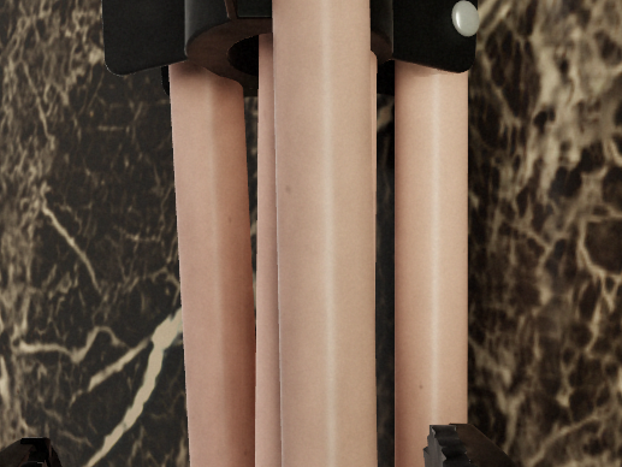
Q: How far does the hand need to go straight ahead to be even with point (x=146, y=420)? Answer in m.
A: 0.087 m
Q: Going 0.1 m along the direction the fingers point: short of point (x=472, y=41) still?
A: no
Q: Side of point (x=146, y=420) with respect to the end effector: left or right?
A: left
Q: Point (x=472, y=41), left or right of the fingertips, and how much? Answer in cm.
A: 3.3 cm to the right
